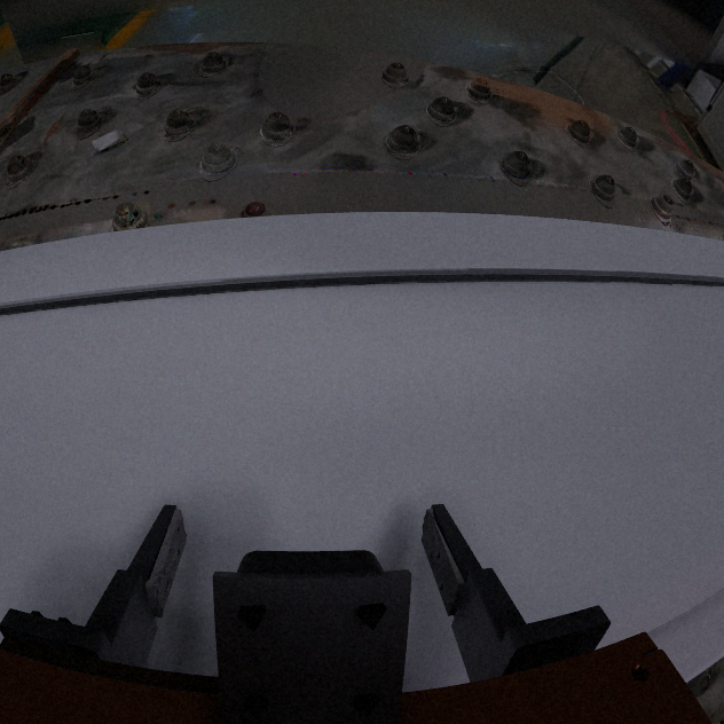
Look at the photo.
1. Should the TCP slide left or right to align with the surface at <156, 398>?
left
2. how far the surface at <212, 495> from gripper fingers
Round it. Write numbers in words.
four centimetres
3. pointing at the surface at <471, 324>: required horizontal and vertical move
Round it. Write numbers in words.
right eight centimetres, up six centimetres
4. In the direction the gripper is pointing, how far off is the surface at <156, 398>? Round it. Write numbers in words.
five centimetres
